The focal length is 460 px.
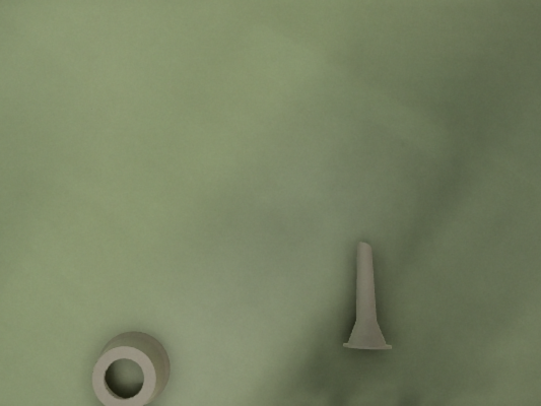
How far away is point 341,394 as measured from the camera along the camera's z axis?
223 mm

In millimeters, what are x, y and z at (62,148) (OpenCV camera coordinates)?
(-104, -27, 227)

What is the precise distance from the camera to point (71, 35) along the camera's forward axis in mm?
231

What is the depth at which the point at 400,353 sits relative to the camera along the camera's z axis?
225 millimetres

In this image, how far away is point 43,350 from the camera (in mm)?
222

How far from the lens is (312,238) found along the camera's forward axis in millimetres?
227

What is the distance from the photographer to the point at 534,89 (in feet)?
0.764

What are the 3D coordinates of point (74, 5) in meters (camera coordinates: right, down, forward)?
(-0.099, -0.100, 0.231)

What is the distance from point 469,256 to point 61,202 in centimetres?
20.2

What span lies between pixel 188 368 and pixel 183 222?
0.232 feet

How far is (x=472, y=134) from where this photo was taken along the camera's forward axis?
23.1 cm

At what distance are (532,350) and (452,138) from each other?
10.8 cm

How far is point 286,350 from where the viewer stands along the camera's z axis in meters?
0.224

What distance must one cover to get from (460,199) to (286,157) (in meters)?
0.087
